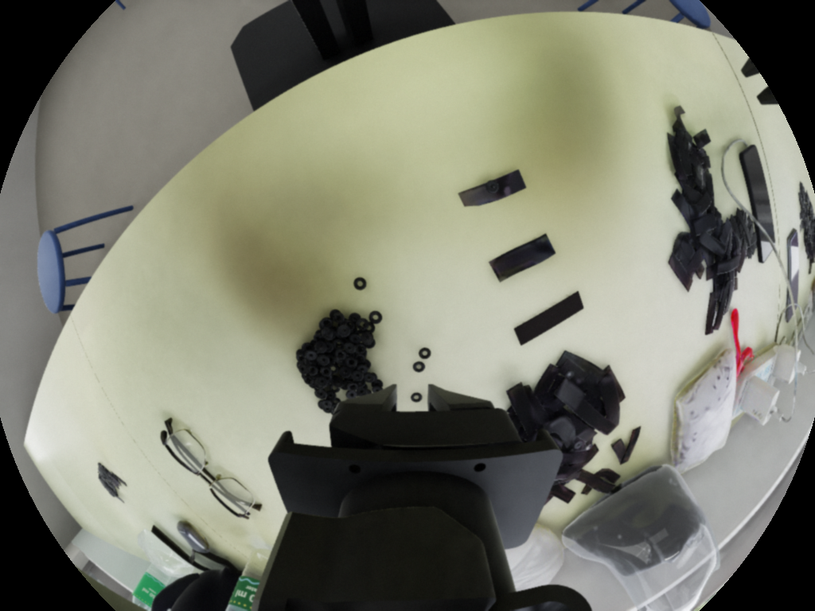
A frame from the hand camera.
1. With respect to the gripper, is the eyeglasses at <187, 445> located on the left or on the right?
left
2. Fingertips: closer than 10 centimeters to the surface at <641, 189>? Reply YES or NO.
NO
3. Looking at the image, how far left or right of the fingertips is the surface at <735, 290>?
right by 39.1 centimeters
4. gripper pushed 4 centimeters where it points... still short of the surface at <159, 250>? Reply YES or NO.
NO
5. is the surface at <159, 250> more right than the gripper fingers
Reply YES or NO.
NO
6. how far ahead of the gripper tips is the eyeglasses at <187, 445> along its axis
1.0 centimeters
